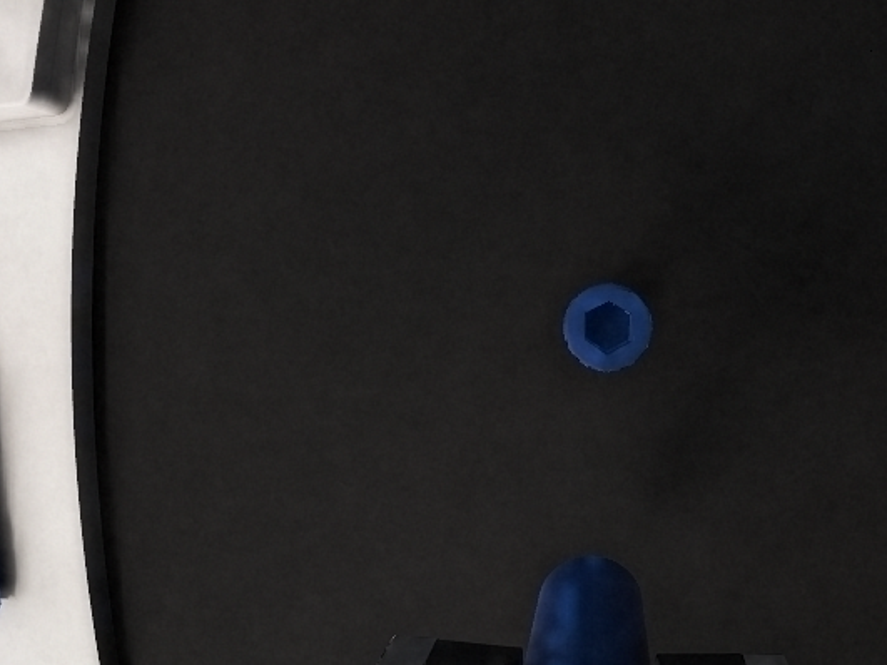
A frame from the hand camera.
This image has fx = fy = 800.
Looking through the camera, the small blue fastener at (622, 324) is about 116 mm away.
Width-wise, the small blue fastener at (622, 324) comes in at 12 mm.
